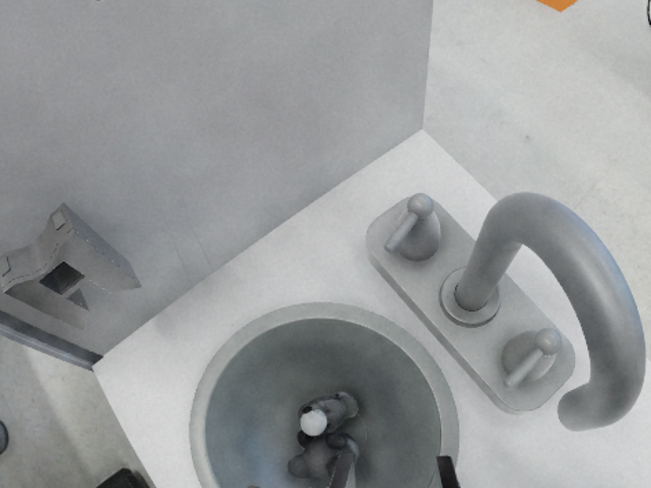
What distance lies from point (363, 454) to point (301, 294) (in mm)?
123

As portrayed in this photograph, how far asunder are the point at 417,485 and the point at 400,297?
121 mm

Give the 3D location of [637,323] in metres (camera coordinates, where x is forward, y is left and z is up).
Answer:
(0.121, -0.093, -0.025)

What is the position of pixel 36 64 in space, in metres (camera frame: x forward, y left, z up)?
(0.141, 0.105, 0.061)

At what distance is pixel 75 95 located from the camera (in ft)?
0.530

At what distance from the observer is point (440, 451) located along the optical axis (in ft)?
0.839

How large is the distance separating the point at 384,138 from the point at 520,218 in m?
0.190

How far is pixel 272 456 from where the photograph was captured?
1.034 ft

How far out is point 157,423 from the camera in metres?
0.287

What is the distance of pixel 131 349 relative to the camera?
0.310m

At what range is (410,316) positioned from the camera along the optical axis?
0.295 metres

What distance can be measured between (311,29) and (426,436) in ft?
0.808

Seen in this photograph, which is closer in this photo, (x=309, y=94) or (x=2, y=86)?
(x=2, y=86)

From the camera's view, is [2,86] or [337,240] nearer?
[2,86]

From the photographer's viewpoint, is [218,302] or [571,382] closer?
[571,382]

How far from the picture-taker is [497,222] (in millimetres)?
170

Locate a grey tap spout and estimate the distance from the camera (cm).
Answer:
(562, 248), 13.3 cm

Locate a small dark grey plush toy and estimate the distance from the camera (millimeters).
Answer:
(324,447), 296 millimeters

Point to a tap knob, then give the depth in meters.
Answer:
[415, 236], 0.269 meters

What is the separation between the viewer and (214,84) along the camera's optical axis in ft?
0.665
